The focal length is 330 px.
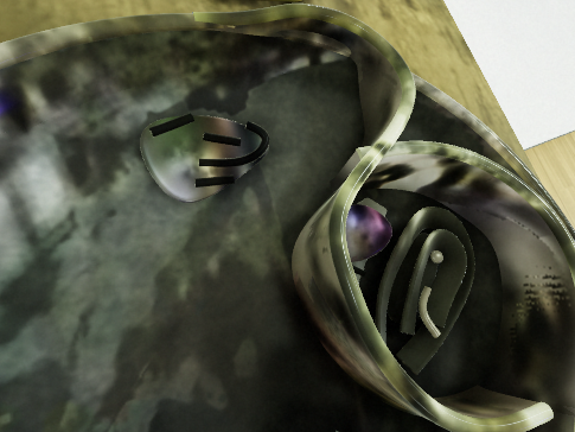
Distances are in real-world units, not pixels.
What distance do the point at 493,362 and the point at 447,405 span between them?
0.115 feet

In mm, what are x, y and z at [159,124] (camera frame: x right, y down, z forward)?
(-49, -36, 133)

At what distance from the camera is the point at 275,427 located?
0.120 metres

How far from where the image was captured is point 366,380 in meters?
0.119

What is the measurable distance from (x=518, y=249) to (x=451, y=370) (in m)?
0.063

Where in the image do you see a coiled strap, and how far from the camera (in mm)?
(413, 264), 142 mm

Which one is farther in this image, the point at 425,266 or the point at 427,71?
the point at 427,71

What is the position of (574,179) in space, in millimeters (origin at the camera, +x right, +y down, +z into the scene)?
(1234, -155, 1307)

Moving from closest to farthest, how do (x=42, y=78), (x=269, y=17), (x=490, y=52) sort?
(x=42, y=78)
(x=269, y=17)
(x=490, y=52)

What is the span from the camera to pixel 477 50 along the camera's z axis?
1.438m

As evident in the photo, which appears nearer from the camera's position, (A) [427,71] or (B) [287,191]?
(B) [287,191]

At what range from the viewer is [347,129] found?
15.9 cm

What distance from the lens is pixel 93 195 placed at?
12.5 cm

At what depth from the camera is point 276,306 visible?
134mm

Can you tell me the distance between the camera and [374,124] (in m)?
0.153

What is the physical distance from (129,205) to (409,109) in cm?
11.2

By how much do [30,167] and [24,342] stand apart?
0.055 m

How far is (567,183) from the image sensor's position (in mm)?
1290
